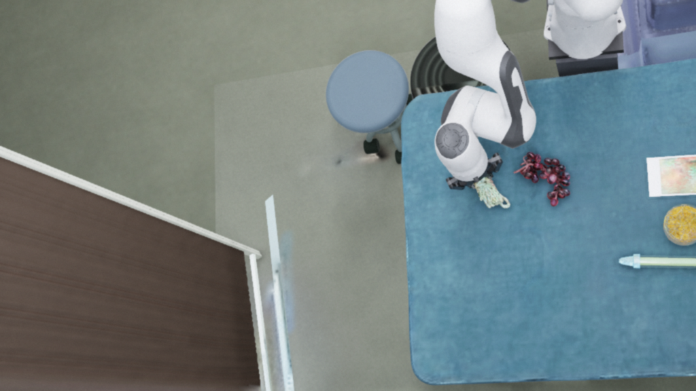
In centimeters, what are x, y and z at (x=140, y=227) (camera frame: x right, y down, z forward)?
(-53.7, 8.4, 227.9)

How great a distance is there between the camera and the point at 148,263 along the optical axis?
2.276m

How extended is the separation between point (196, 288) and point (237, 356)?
0.284m

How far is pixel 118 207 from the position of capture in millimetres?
2198

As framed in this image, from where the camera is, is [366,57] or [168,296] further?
[366,57]

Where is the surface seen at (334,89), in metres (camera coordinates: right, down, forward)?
(-0.040, -0.319, 2.654)

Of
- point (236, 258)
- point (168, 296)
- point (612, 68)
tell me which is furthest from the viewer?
point (236, 258)

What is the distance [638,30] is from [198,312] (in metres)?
1.409

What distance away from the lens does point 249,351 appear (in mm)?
2760

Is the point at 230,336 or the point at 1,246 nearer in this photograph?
the point at 1,246

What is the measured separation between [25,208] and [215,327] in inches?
33.64

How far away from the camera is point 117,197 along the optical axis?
219.6 centimetres

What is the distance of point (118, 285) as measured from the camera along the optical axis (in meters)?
2.106

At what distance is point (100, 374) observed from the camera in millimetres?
1947

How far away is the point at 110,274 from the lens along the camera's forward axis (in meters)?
2.086

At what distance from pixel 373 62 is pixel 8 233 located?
4.097 ft

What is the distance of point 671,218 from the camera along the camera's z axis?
1.898 meters

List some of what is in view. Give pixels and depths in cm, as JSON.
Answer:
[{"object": "stool", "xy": [370, 75], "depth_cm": 262.9}, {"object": "photo card", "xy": [680, 181], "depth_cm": 194.7}]
